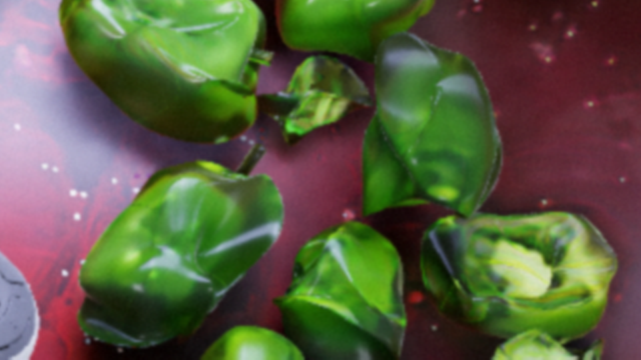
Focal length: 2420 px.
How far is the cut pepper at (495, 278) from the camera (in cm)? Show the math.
Real size ≈ 11.4 cm
Edges: (422, 278), (612, 278)
Size in pixels = 612 - 422 = 190 px
Depth = focal length × real size / size in pixels = 2420 × 11.4 / 190 = 145.2 cm
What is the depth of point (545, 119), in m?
1.47
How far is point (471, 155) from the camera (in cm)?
134.2
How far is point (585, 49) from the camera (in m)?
1.51
